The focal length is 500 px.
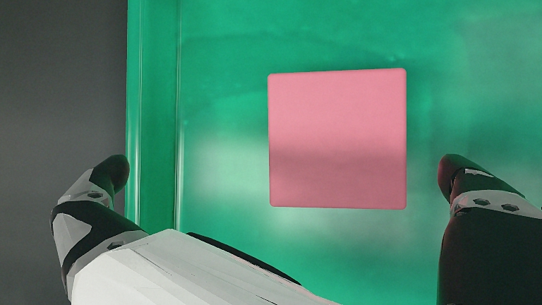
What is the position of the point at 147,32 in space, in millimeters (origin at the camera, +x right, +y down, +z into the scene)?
(-67, -65, 268)

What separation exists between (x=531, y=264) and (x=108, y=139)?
10.14 inches

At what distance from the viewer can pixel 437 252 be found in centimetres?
26.0

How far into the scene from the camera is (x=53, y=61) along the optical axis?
0.314 m

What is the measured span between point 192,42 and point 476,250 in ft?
0.712

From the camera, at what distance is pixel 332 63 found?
269 mm

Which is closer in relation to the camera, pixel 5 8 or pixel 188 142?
pixel 188 142

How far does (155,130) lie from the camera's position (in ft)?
0.912

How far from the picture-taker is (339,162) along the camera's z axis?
212 millimetres

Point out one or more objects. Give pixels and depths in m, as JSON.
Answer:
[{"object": "pink block", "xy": [309, 117], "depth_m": 0.214}]

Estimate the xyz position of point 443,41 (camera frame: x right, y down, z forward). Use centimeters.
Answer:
(8.8, -5.7, 25.5)

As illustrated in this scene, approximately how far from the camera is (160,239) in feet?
0.319

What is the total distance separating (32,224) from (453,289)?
294 millimetres

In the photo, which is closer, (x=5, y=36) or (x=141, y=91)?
(x=141, y=91)

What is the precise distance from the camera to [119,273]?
0.291 ft

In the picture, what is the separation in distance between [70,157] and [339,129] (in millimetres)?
187

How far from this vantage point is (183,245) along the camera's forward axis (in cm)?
9.5

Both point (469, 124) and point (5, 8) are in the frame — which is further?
point (5, 8)
